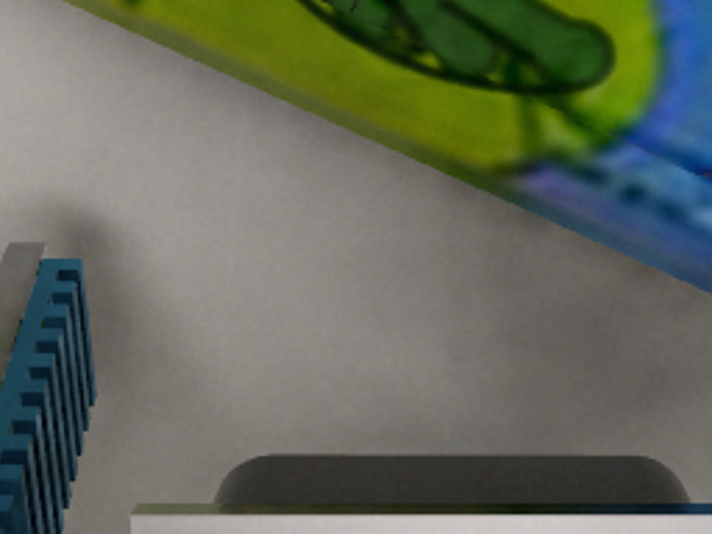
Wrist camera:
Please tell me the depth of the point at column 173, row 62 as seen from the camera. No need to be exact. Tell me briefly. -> Close to 20 centimeters.
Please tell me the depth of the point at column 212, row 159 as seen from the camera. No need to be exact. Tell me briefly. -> Close to 20 centimeters.
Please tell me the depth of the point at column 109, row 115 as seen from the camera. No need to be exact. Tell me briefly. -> Close to 20 centimeters.
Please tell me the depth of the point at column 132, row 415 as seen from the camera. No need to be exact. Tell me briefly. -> Close to 22 centimeters.
